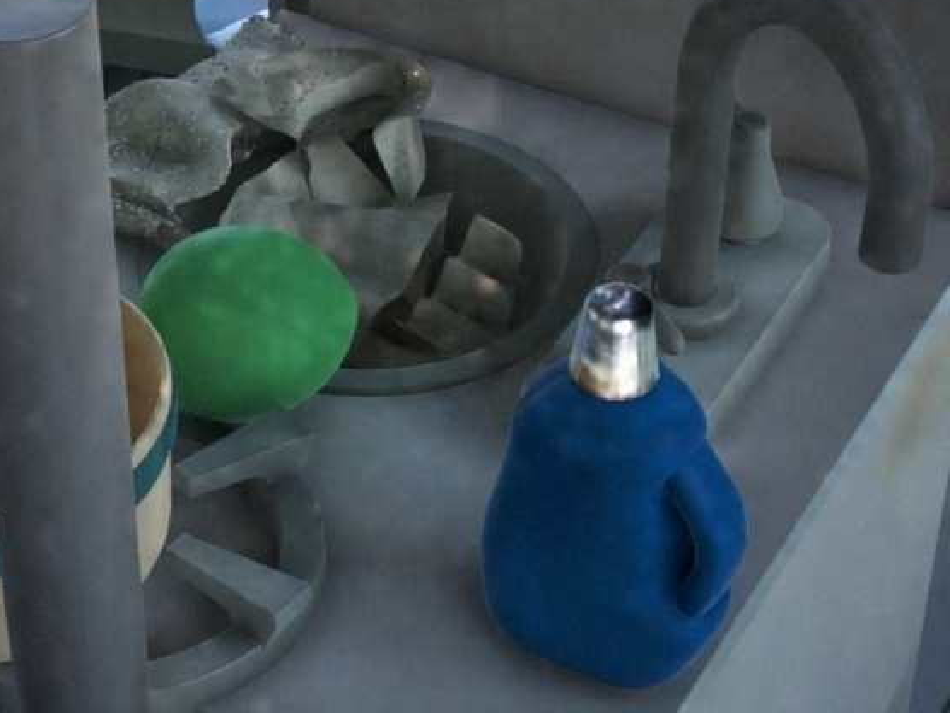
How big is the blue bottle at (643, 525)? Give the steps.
Actual size ≈ 7.3 cm
Edge pixels: (495, 482), (742, 554)
Apparent size = √((742 − 495)² + (554 − 482)²) = 257 px
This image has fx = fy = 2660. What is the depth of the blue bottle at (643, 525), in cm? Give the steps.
Distance from the camera = focal length × actual size ÷ apparent size = 2660 × 7.3 ÷ 257 = 75.6 cm
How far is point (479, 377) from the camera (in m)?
0.900
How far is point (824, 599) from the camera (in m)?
0.917
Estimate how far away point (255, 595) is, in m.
0.780
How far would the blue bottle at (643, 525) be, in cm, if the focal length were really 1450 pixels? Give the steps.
Distance from the camera = focal length × actual size ÷ apparent size = 1450 × 7.3 ÷ 257 = 41.2 cm
